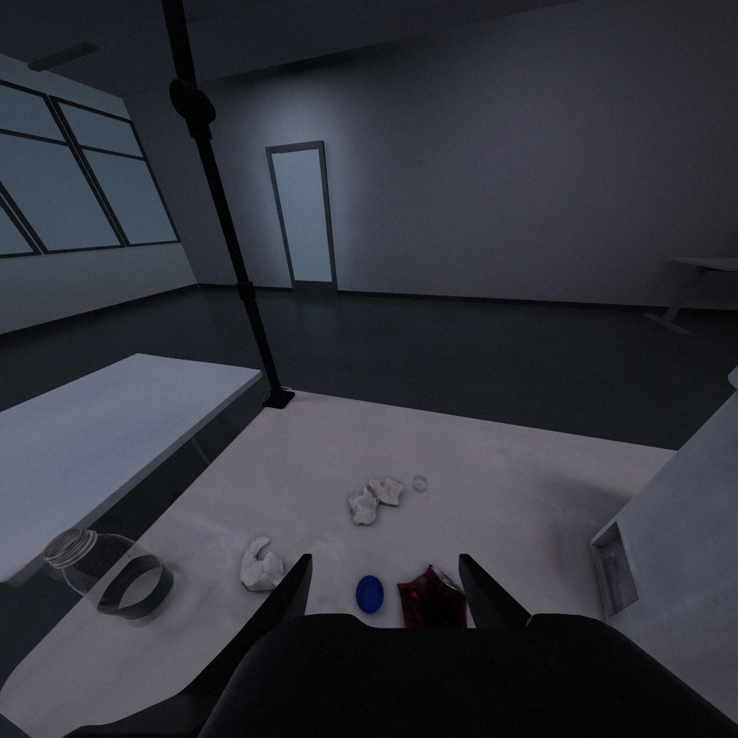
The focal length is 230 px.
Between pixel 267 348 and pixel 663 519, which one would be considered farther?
pixel 267 348

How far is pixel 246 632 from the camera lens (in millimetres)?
76

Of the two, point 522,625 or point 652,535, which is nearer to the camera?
point 522,625

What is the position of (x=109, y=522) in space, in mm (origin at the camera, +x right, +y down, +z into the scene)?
(-1257, 743, 1119)

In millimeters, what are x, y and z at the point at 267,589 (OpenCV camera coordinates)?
(-144, 312, 327)

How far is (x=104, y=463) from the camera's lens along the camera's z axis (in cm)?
52.5

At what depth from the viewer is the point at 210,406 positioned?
2.234ft

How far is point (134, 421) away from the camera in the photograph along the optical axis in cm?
63.7

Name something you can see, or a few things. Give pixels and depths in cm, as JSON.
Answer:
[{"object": "crumpled white paper", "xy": [372, 496], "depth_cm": 44.2}, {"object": "blue bottle cap", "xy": [371, 587], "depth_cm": 33.7}, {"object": "clear plastic bottle", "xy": [90, 565], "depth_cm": 24.3}]

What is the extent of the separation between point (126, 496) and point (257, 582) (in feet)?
4.908

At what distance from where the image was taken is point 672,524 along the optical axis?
246mm

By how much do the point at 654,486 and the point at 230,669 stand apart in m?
0.444

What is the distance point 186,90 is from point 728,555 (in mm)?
822

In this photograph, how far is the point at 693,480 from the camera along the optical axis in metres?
0.235

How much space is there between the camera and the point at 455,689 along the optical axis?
0.060ft

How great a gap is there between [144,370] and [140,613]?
0.847 m

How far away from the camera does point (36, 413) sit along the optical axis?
67.4 centimetres

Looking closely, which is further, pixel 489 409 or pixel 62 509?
pixel 489 409
